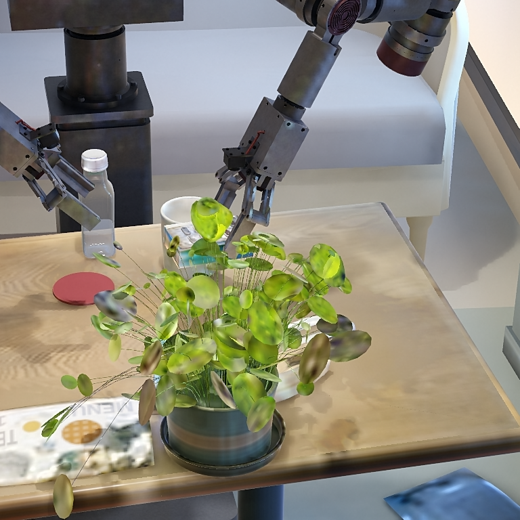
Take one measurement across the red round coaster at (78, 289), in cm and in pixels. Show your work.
Actual size ≈ 9.0 cm
Edges: (52, 289), (114, 289)
Size in pixels = 114 - 52 = 62 px
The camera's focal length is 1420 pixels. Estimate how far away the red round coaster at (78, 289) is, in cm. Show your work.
Distance = focal length × actual size / size in pixels = 1420 × 9.0 / 62 = 206.1 cm
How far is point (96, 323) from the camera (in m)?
1.674
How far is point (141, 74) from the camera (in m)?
2.459
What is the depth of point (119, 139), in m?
2.349
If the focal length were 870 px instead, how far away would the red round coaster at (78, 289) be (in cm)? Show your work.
Distance = focal length × actual size / size in pixels = 870 × 9.0 / 62 = 126.3 cm
